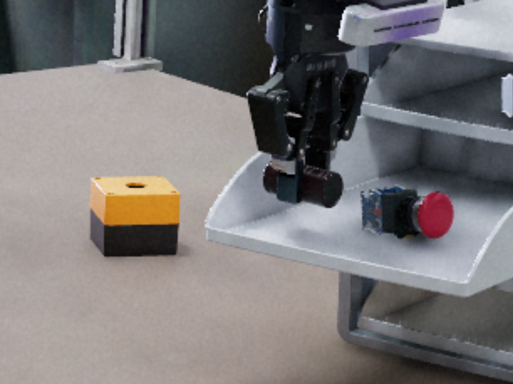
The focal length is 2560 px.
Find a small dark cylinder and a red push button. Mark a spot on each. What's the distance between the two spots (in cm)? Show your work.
Small dark cylinder: at (329, 195), depth ~ 209.0 cm
Red push button: at (394, 217), depth ~ 211.1 cm
Difference in the image plane ~ 5.8 cm
Depth difference = 211.1 - 209.0 = 2.1 cm
Straight-line distance = sqrt(difference in the image plane**2 + depth difference**2) = sqrt(5.8**2 + 2.1**2) = 6.2 cm
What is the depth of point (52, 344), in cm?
229.1
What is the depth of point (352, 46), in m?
2.059
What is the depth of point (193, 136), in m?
3.087
